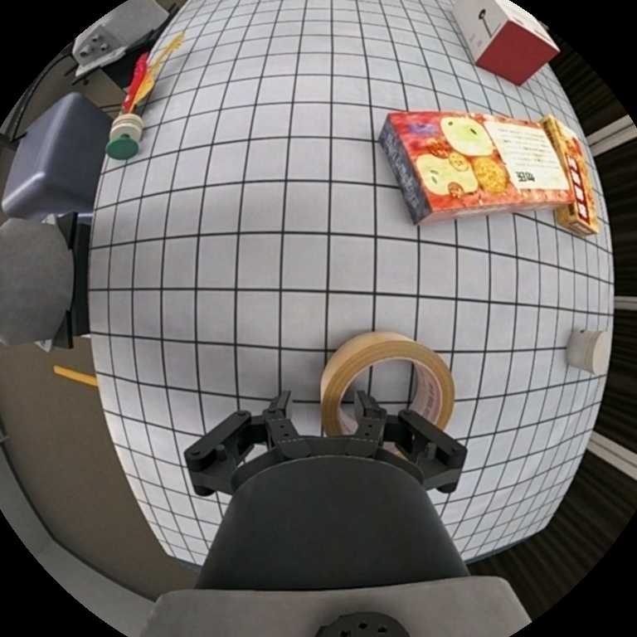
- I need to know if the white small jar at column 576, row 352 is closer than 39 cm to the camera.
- Yes
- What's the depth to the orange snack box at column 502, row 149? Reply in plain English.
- The depth of the orange snack box at column 502, row 149 is 15.0 cm.
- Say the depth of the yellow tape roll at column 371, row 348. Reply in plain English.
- The yellow tape roll at column 371, row 348 lies at roughly 16.0 cm from the camera.
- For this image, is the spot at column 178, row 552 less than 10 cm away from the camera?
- No
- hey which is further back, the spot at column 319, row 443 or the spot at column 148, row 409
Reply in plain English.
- As for the spot at column 319, row 443 and the spot at column 148, row 409, the farther away is the spot at column 148, row 409.
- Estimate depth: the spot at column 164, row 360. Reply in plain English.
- The estimated depth of the spot at column 164, row 360 from the camera is 21.1 cm.
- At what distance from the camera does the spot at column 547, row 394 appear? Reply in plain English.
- The camera is separated from the spot at column 547, row 394 by 21.2 cm.
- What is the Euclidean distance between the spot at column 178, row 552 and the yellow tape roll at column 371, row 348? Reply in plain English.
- The 3D distance between the spot at column 178, row 552 and the yellow tape roll at column 371, row 348 comes to 44.1 cm.
